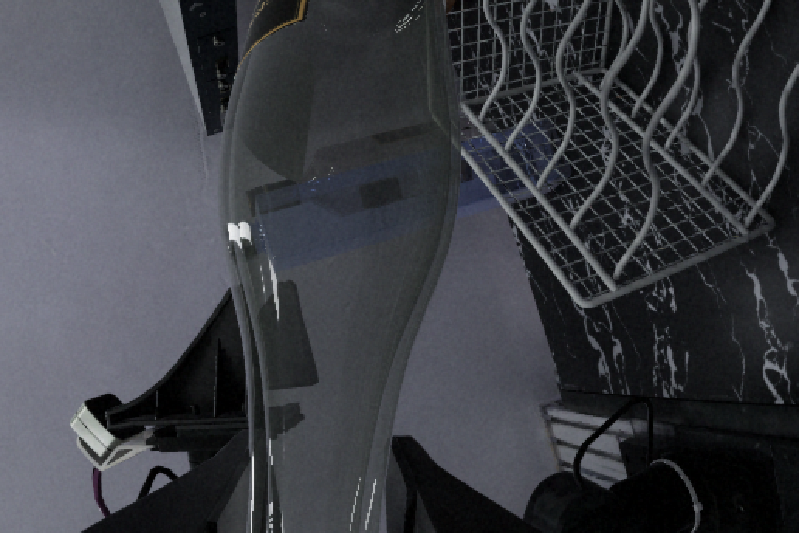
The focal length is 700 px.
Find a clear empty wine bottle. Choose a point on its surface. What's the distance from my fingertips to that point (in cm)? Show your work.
Where the fingertips would meet: pixel (323, 488), depth: about 18.2 cm
Clear empty wine bottle: pixel (369, 188), depth: about 18.0 cm
Ahead = object depth - fingertip depth = 18.0 - 18.2 = -0.2 cm
Right of the fingertips: about 1.2 cm
Down from the fingertips: about -8.1 cm
Straight-line distance = sqrt(ahead^2 + right^2 + down^2) = sqrt((-0.2)^2 + 1.2^2 + (-8.1)^2) = 8.2 cm
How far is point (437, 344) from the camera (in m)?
0.826
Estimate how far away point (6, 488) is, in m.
0.745
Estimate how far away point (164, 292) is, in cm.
80.7
